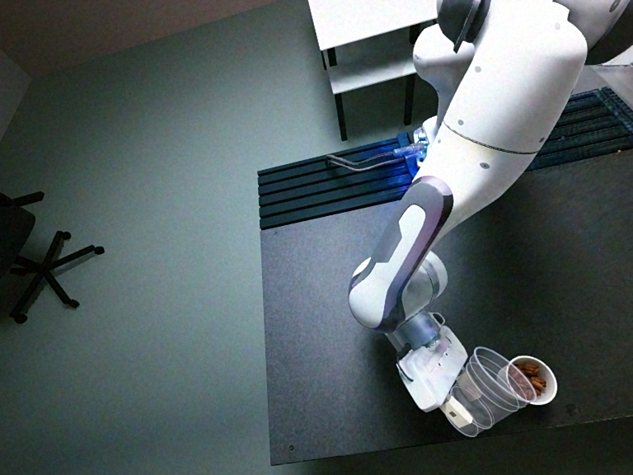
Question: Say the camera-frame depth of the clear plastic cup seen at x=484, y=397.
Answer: 46.5cm

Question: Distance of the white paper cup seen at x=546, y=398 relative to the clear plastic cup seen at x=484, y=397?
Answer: 20.0cm

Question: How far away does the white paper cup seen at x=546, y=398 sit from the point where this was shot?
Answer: 56.1cm

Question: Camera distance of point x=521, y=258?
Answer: 76.8cm

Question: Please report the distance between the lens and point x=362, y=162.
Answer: 87.1cm

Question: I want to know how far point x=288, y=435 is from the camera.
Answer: 68.4cm

